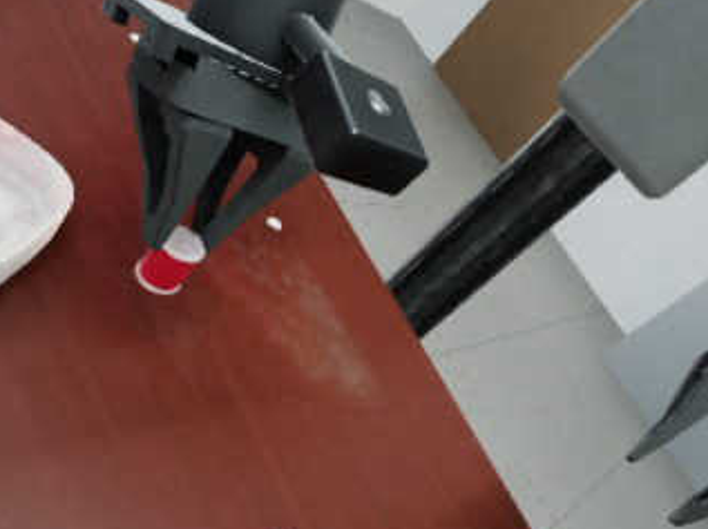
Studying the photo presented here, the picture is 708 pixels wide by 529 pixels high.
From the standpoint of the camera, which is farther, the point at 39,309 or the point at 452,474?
the point at 452,474

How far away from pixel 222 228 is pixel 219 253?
0.150 metres

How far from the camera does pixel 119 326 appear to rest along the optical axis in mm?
380

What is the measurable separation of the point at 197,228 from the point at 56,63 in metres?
0.237

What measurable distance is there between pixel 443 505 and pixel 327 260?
0.723 feet

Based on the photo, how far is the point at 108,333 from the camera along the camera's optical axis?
37.3 centimetres

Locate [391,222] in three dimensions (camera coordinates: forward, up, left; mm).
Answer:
(2243, 140, -146)

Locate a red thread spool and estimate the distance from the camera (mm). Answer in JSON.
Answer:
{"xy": [168, 268], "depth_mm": 323}

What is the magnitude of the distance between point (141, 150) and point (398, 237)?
1.904 meters

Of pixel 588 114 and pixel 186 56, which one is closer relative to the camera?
pixel 186 56

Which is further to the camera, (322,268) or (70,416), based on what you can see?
(322,268)

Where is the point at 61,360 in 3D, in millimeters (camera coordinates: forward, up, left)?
(347, -51, 144)

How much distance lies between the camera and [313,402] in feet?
1.401

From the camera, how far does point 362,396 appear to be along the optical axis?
459mm

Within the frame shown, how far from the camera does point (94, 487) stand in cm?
31.3

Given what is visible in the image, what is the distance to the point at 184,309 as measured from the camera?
16.38 inches

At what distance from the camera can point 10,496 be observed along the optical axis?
292mm

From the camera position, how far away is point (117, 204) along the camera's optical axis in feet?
1.449
